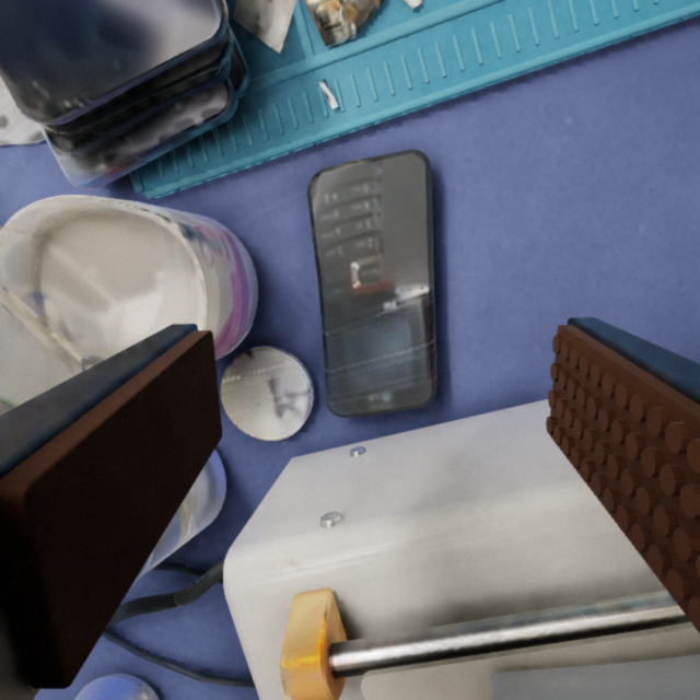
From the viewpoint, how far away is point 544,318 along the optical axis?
22.9 centimetres

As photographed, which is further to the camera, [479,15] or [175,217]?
[479,15]

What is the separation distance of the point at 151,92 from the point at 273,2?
0.226 feet

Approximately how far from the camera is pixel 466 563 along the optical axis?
0.147 meters

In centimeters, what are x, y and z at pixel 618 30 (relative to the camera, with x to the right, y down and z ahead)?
(10.0, -11.9, 20.1)

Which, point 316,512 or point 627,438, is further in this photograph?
point 316,512

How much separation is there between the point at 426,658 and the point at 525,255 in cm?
15.8

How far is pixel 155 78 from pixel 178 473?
0.522 feet

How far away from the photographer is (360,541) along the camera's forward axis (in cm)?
15.5

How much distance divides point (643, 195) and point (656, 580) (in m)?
0.148

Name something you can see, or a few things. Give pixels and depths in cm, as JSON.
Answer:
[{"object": "dark grey phone", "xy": [392, 360], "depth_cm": 22.4}, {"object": "round lid", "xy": [275, 410], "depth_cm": 24.4}, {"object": "black cable", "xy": [209, 580], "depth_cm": 22.1}]

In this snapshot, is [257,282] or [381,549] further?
[257,282]

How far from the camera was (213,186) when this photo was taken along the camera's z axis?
0.238m

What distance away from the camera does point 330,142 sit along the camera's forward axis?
0.748ft

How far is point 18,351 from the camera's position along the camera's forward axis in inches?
6.35

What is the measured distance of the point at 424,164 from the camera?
8.29 inches

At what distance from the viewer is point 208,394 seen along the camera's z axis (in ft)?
0.295

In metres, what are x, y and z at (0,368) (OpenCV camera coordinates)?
(-0.100, 0.005, 0.154)
